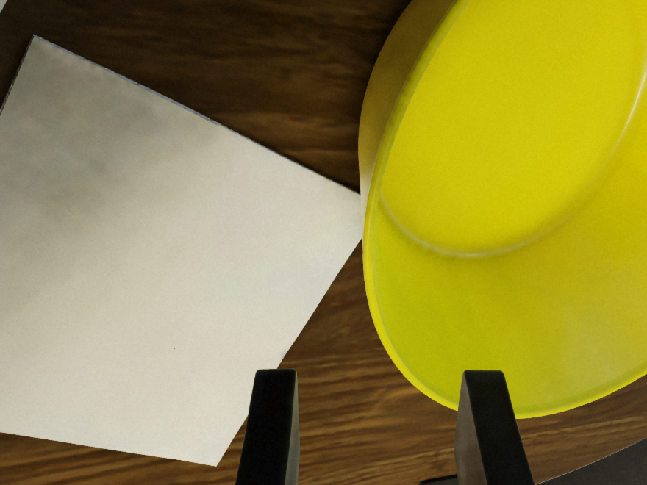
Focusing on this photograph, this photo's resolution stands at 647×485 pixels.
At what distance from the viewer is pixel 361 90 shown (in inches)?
9.09

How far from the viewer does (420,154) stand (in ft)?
0.808

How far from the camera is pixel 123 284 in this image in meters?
0.226

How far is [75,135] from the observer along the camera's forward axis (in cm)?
19.8

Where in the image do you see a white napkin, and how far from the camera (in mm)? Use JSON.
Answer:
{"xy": [98, 182], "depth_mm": 207}

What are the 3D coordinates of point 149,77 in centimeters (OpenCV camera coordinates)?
(-4.8, -4.6, 20.2)

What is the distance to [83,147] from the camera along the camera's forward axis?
201 millimetres

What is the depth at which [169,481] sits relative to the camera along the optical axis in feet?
0.921

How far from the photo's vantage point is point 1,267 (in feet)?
0.683

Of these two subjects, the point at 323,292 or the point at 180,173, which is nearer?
the point at 180,173

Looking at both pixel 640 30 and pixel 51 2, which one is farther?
pixel 640 30

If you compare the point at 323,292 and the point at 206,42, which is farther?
the point at 323,292

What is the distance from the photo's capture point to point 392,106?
0.165m

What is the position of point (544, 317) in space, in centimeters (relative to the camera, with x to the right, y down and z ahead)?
(8.2, 2.8, 26.6)

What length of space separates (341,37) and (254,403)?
0.445 feet

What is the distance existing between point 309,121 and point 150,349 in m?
0.092

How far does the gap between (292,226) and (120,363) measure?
0.072 meters

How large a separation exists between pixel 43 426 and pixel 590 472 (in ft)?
4.160
